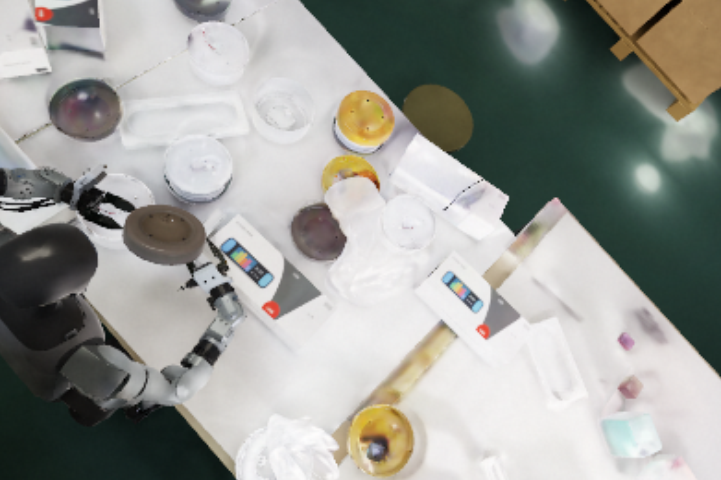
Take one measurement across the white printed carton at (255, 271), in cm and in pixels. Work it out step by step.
Physical size ≈ 34.5 cm
Edges: (215, 234), (317, 330)
Apparent size = sqrt((317 - 215)^2 + (330 - 234)^2) = 140 px
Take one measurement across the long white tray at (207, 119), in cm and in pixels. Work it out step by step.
Physical size ≈ 32.9 cm
Edges: (119, 125), (245, 113)
Apparent size = sqrt((245 - 119)^2 + (125 - 113)^2) = 127 px
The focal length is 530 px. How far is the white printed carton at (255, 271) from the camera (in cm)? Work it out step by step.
Distance = focal length * physical size / apparent size = 530 * 34.5 / 140 = 130.6 cm
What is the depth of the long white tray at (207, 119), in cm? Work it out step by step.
Distance = focal length * physical size / apparent size = 530 * 32.9 / 127 = 137.3 cm
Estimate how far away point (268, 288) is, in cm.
131.9
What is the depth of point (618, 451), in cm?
152.6
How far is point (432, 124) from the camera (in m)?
2.075
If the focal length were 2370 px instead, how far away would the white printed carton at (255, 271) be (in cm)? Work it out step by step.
Distance = focal length * physical size / apparent size = 2370 * 34.5 / 140 = 584.0 cm
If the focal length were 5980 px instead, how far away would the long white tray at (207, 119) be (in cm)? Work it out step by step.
Distance = focal length * physical size / apparent size = 5980 * 32.9 / 127 = 1549.1 cm
